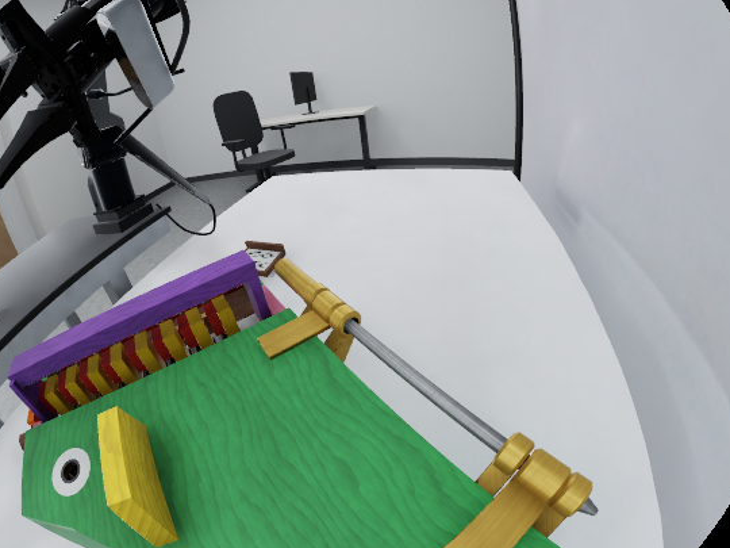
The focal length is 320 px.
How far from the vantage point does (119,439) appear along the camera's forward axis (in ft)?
0.241

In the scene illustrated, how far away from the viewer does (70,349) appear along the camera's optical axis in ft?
0.345

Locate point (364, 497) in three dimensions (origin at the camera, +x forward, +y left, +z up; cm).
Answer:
(8.4, -0.1, -7.0)

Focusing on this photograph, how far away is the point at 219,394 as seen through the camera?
0.394ft

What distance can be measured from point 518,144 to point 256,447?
119.6cm

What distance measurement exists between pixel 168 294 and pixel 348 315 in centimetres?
9.0

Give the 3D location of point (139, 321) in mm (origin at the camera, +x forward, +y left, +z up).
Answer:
(127, 109, -25)

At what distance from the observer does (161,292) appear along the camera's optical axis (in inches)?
5.45

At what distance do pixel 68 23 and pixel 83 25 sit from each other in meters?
0.012

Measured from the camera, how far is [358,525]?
0.075 meters

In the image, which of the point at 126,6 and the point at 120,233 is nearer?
the point at 126,6

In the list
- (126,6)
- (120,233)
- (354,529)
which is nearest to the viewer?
(354,529)

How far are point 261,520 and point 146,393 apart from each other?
0.085m

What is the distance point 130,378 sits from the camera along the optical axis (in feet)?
0.437

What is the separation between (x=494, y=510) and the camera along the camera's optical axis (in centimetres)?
7.2

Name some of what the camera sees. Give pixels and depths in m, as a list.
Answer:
- pin [481,429]: 0.093 m
- rail [120,318]: 0.122 m

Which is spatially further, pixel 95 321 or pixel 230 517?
pixel 95 321

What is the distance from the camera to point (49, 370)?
98 mm
